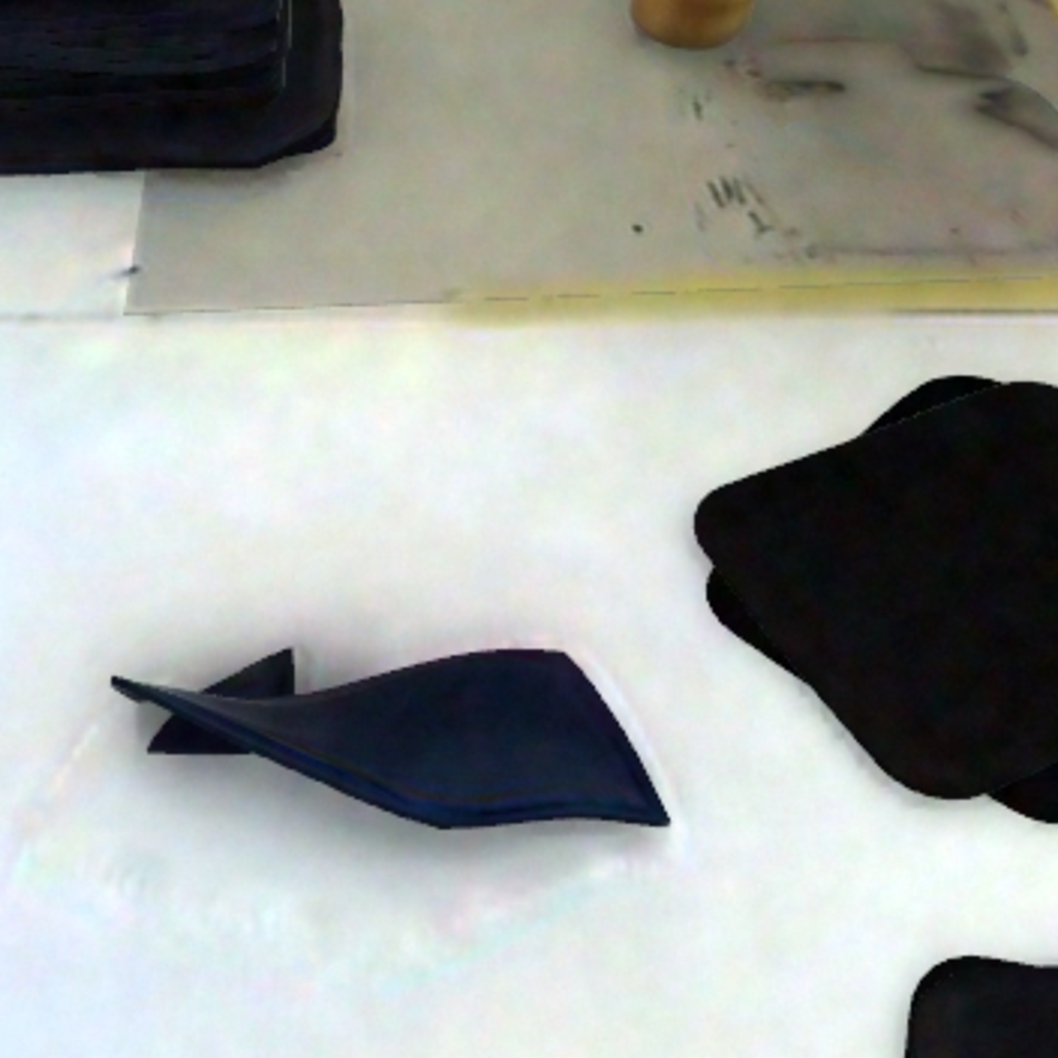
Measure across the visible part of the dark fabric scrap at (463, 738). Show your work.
Real span: about 11.1 cm
Edges: (156, 735), (630, 740)
Apparent span = sqrt((630 - 156)^2 + (740 - 735)^2) = 474 px
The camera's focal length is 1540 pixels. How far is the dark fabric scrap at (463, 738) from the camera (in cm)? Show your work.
Depth = focal length * real span / apparent span = 1540 * 11.1 / 474 = 36.1 cm
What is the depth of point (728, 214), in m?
0.507
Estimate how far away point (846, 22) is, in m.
0.590
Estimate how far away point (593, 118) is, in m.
0.543
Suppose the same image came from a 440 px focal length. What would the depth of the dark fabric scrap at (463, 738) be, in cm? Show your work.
Depth = focal length * real span / apparent span = 440 * 11.1 / 474 = 10.3 cm
